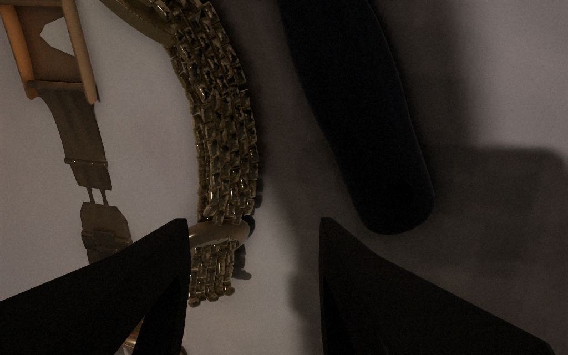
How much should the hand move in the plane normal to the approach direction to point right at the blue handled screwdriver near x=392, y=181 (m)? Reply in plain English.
0.036 m to the right and 0.003 m up, then it's aligned.
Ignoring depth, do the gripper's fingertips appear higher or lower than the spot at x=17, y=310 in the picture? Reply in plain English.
The gripper's fingertips are higher in the picture.
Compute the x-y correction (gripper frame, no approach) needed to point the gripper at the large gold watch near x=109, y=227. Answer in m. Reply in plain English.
The alignment correction needed for the large gold watch near x=109, y=227 in gripper coordinates is 0.063 m to the left and 0.052 m down.
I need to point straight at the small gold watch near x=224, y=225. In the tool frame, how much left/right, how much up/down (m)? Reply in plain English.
The in-plane displacement from the gripper axis to the small gold watch near x=224, y=225 amounts to 0.013 m to the left and 0.030 m down.
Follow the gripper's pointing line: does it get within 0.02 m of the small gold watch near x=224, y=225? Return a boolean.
false
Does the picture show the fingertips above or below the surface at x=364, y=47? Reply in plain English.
The fingertips appear below the surface at x=364, y=47 in the picture.
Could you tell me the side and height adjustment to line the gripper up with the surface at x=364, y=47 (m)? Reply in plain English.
Move the gripper 0.027 m to the right and 0.039 m up.
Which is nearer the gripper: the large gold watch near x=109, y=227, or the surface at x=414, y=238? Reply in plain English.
closer: the surface at x=414, y=238
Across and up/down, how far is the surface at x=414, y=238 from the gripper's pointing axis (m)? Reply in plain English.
To line the gripper up with the surface at x=414, y=238 in its own frame, it should move 0.050 m to the right and 0.031 m down.
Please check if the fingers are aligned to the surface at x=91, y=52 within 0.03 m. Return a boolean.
false
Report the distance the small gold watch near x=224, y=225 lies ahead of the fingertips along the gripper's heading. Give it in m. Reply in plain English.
It's 0.051 m.
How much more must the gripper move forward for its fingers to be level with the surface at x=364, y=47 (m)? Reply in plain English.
0.027 m along the approach axis.
